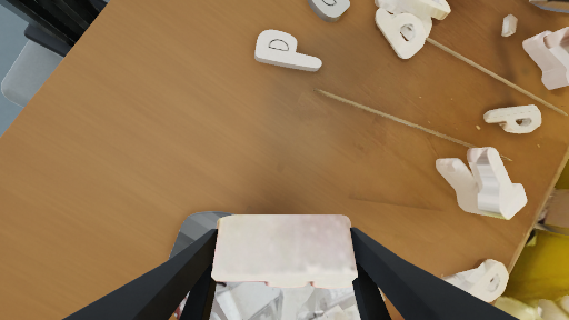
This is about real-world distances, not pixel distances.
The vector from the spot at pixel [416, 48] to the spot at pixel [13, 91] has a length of 87.8 cm.
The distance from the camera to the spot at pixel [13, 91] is 62.9 cm.
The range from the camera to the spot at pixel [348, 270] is 9.7 cm.
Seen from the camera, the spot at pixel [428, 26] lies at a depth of 26.4 cm.
